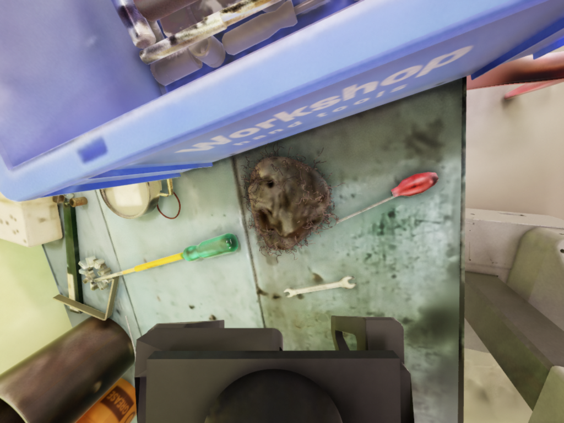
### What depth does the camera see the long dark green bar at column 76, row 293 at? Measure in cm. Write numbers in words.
Forty centimetres.

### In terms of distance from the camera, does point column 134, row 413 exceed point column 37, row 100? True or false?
True.

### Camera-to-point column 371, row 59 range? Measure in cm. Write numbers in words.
Eight centimetres.

